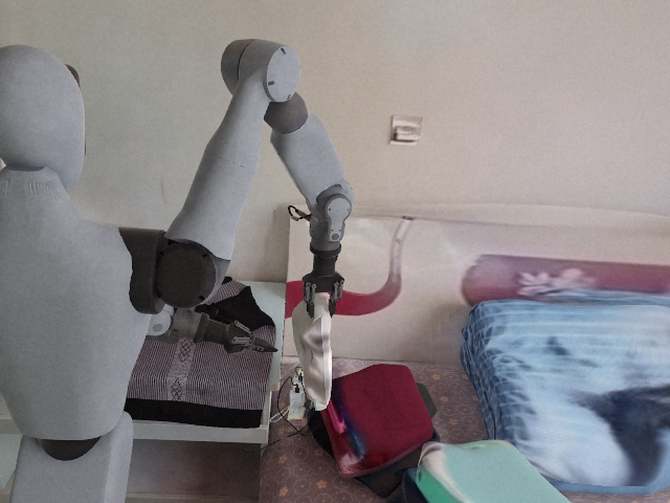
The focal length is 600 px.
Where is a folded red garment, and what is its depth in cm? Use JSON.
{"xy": [393, 425], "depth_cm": 155.1}
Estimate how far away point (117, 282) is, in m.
0.883
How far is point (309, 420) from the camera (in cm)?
164.7
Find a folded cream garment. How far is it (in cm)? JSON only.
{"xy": [303, 326], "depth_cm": 142.1}
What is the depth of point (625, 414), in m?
1.565
